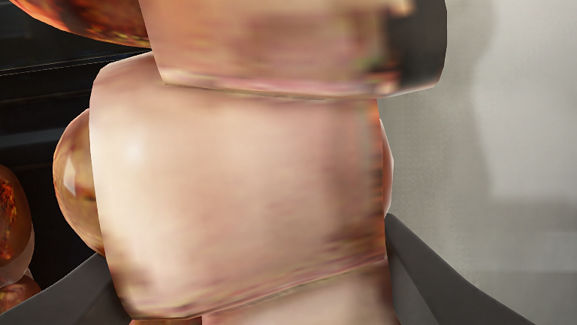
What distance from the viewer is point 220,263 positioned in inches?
3.43

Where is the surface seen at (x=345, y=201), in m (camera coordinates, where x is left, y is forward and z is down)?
(-0.008, 0.088, 0.005)

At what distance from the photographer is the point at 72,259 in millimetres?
240

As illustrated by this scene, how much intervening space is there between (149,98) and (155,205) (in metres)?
0.013

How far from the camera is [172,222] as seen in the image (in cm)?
8.2

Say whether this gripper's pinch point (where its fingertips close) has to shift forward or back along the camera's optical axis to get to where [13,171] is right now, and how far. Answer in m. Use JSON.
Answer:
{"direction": "forward", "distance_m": 0.100}

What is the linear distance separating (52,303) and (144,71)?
0.031 m

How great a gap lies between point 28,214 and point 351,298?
146 mm

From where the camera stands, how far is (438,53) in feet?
0.254

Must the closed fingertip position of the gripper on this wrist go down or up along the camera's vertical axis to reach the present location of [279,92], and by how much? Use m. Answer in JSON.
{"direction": "up", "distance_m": 0.023}

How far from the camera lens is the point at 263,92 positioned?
8.5cm

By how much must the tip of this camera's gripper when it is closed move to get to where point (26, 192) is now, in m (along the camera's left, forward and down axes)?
(0.086, 0.104, -0.004)

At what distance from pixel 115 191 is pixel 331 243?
3.0 cm

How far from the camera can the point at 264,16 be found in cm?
7.3

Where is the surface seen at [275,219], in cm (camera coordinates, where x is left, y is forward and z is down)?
(0.2, 8.7, 0.7)

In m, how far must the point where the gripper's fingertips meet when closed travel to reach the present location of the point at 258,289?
0.029

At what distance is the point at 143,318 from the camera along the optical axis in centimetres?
9.1

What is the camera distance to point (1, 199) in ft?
0.657

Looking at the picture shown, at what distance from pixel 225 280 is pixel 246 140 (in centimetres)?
2.0

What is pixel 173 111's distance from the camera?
0.083m

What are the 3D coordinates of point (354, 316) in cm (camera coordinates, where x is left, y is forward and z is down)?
(-1.0, 10.0, 2.3)
